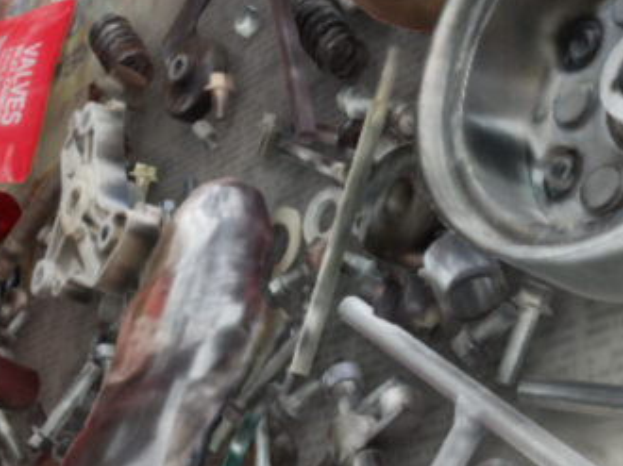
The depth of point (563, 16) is 399 millimetres.
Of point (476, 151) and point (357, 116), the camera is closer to point (476, 151).
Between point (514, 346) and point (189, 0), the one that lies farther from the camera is point (189, 0).
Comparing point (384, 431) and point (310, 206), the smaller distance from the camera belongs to point (384, 431).
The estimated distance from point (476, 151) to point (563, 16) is 49 millimetres.
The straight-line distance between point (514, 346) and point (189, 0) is 279 millimetres.
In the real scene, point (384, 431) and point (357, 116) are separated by 122 millimetres, point to point.
